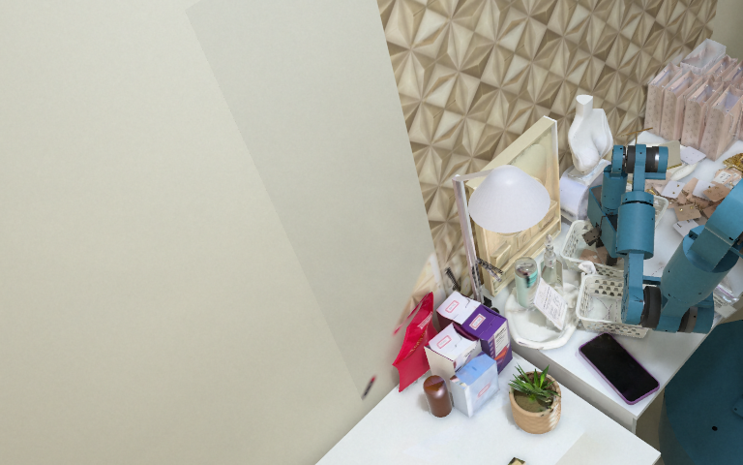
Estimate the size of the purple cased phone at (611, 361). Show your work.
Real size ≈ 16.4 cm
Edge pixels: (590, 340), (647, 397)
Apparent size = √((647 - 590)² + (397 - 340)²) = 81 px
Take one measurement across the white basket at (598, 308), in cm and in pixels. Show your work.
Real size ≈ 12.2 cm
Edge pixels: (610, 332), (619, 277)
Apparent size = √((619 - 610)² + (332 - 277)²) = 56 px
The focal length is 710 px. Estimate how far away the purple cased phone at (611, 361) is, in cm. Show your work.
Distance from the camera = focal length · real size / apparent size = 710 · 16.4 / 81 = 143.8 cm
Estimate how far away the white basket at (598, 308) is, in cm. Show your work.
Distance from the camera = focal length · real size / apparent size = 710 · 12.2 / 56 = 154.7 cm
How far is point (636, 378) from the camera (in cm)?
142.4
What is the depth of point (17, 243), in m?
0.857
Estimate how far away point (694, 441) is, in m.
1.795
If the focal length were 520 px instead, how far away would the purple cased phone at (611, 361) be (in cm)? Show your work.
Distance from the camera = focal length · real size / apparent size = 520 · 16.4 / 81 = 105.3 cm
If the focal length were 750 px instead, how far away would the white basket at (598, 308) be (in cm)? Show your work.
Distance from the camera = focal length · real size / apparent size = 750 · 12.2 / 56 = 163.4 cm
